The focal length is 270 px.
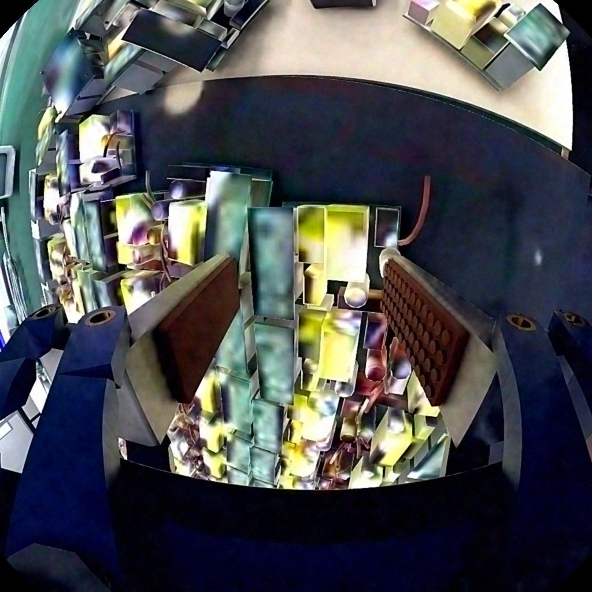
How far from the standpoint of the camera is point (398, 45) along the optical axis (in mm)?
78

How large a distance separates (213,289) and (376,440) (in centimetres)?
12.7

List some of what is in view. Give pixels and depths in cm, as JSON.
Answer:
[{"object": "small circuit board", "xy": [116, 136], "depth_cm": 10.9}, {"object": "small circuit module", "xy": [492, 68], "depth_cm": 5.8}]

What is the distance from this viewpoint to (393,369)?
0.350 ft

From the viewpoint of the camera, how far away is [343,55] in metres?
0.087

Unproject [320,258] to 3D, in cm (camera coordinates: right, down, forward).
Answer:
(1.0, -1.4, 10.4)

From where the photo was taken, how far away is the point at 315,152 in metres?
0.106

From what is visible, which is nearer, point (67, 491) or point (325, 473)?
point (67, 491)

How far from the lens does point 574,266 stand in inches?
7.94

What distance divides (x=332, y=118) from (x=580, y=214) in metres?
0.130

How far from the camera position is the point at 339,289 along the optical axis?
4.80 inches

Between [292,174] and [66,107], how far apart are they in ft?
0.557

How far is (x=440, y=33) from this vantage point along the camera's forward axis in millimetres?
60

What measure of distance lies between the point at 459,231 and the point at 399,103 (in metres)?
0.061

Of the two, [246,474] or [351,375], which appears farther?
[246,474]

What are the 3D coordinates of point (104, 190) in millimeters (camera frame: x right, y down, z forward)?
(-130, -71, 141)

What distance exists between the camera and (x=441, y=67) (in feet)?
0.252
